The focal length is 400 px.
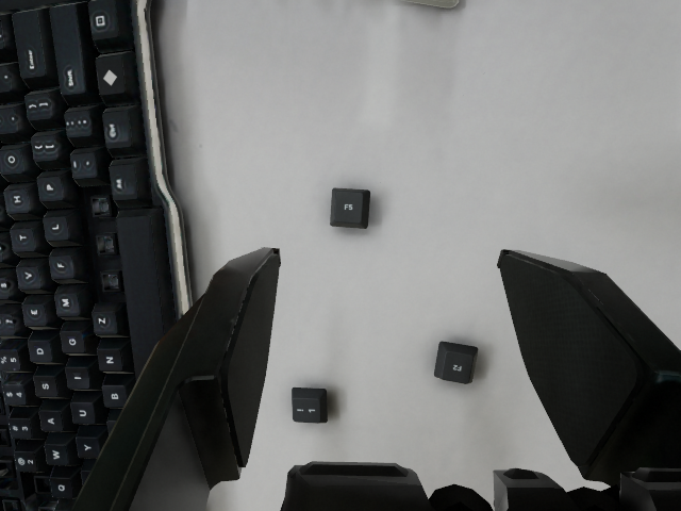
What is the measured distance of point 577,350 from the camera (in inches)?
2.90

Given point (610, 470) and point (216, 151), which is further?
point (216, 151)

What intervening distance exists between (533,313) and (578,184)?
118mm

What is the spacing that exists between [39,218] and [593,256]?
269 millimetres

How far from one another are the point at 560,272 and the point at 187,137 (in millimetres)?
183

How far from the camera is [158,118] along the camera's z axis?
194 mm

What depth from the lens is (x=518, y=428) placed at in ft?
0.645

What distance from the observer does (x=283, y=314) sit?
0.207m

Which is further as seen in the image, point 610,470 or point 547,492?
point 610,470

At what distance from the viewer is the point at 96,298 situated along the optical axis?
211 mm

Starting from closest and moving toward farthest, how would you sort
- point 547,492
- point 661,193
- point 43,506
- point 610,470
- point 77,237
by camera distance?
point 547,492 → point 610,470 → point 661,193 → point 77,237 → point 43,506

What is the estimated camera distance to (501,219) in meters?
0.185

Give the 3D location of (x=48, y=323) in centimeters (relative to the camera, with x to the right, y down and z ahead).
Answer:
(-15.0, 3.5, 20.5)

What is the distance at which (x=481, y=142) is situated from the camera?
0.598 ft

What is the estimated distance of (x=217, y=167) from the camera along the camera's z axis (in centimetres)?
20.2

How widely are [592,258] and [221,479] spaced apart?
17.9cm

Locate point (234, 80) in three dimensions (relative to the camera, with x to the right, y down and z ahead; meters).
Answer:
(-0.052, -0.085, 0.195)
